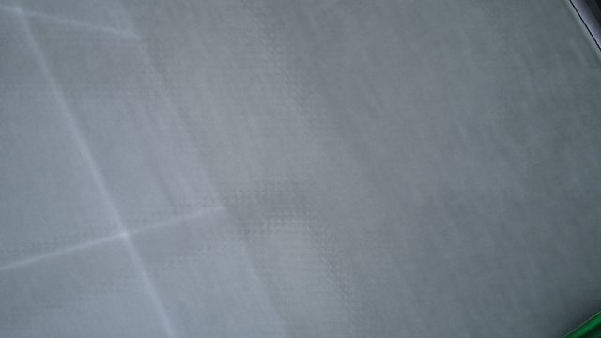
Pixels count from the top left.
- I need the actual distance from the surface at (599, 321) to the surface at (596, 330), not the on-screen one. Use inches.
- About 0.1 in.
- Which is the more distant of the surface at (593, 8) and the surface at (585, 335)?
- The surface at (593, 8).
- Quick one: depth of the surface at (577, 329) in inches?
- About 7.0 in.
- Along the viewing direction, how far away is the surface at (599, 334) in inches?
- About 6.8 in.
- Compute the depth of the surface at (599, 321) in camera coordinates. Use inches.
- About 6.8 in.
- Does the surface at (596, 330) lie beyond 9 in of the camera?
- No.
